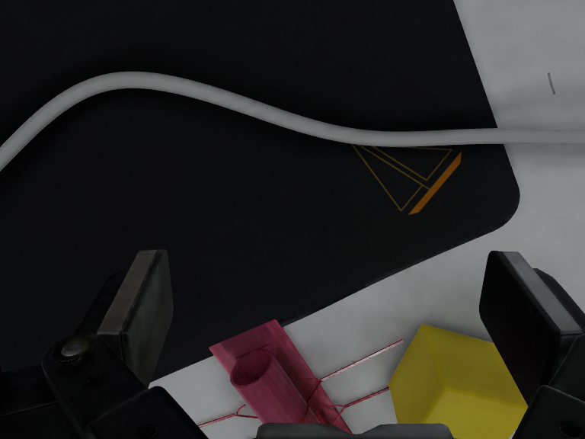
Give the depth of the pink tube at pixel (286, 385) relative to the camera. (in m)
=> Around 0.294 m.
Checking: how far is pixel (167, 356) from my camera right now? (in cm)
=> 30.7 cm or so.
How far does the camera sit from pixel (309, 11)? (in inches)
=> 8.7 in, roughly.
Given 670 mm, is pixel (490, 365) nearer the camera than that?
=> Yes
